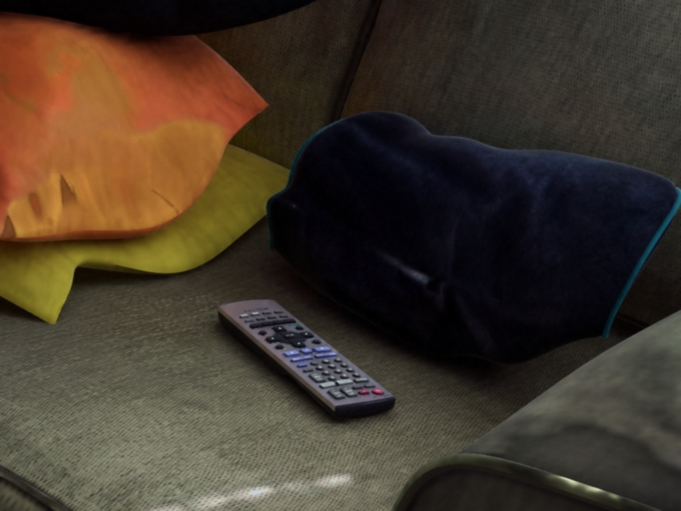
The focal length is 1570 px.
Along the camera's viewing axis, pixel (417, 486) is 0.7 meters out.
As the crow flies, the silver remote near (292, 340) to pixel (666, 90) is 0.4 meters.
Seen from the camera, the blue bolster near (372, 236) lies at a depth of 1.2 meters.
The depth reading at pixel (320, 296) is 1.3 meters.
